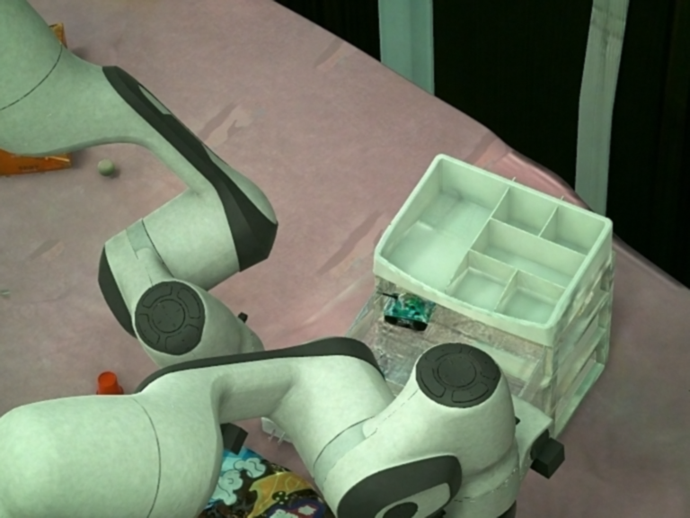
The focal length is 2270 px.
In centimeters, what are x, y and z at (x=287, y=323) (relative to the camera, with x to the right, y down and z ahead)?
(-6.6, 7.4, 262.6)

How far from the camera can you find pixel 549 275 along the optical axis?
2.407 m

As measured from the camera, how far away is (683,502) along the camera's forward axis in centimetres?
243.7

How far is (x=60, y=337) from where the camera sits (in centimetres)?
262.6

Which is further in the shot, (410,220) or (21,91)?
(410,220)

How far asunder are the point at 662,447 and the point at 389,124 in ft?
1.926

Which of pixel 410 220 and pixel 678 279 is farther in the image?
pixel 678 279

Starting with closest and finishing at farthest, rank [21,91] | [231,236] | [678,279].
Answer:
[21,91], [231,236], [678,279]

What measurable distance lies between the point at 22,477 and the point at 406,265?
2.740 ft

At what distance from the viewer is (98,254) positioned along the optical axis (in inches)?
106.63

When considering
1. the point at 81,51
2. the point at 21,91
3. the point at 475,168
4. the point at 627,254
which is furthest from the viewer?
the point at 81,51

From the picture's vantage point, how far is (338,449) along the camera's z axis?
1.884 meters

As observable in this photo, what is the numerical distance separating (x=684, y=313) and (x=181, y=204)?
68.3cm

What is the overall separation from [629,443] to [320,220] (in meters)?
0.485

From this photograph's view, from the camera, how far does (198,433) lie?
5.729 feet

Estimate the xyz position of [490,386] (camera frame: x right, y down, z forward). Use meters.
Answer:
(0.119, 0.105, 1.867)

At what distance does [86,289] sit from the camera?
267.4 centimetres

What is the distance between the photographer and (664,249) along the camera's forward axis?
10.584 ft

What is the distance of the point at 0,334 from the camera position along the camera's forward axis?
263.3 centimetres

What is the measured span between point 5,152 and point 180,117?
22.8 cm

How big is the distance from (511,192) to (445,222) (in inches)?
3.23

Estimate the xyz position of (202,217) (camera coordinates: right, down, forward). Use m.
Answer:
(-0.138, -0.041, 2.203)
